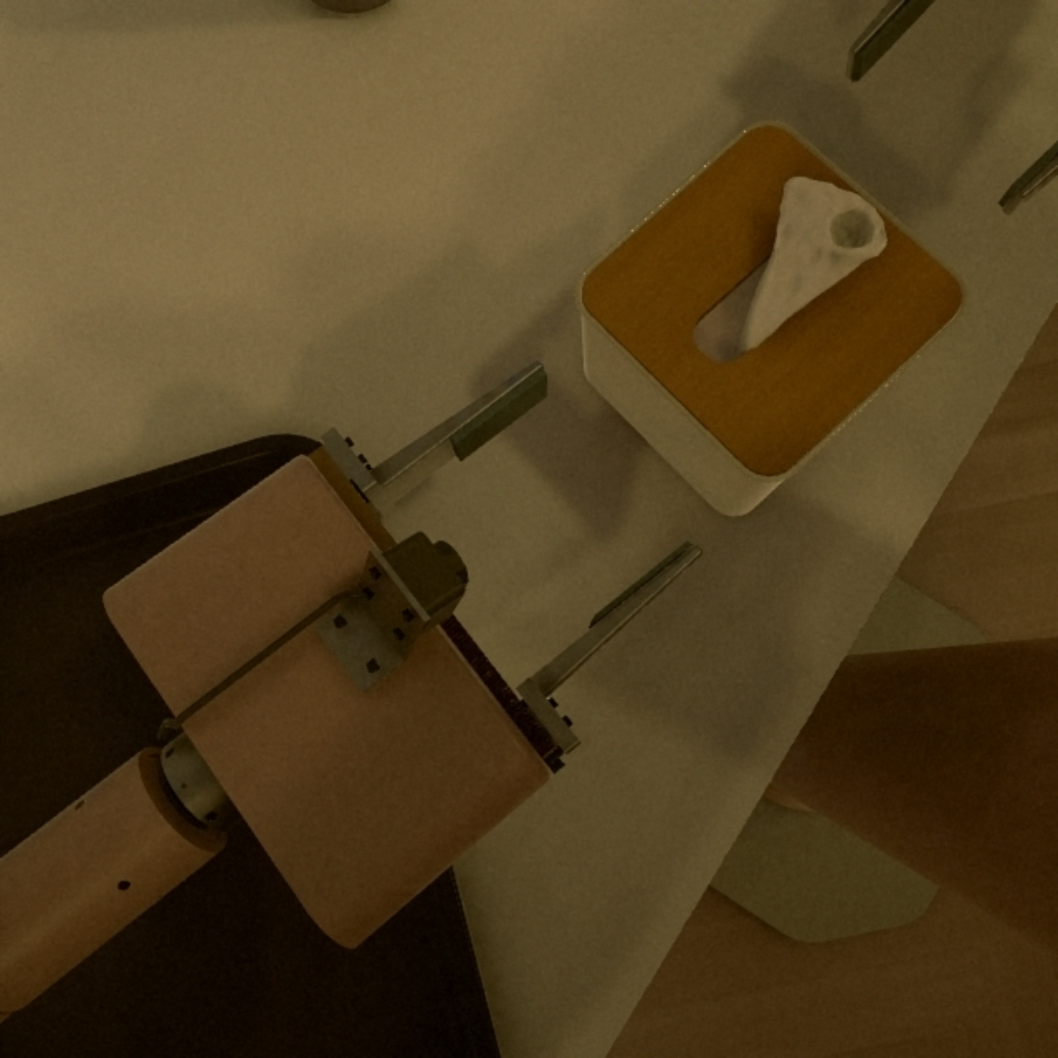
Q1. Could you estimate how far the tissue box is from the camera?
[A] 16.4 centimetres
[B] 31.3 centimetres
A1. [B] 31.3 centimetres

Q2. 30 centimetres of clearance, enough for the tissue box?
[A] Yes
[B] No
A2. [A] Yes

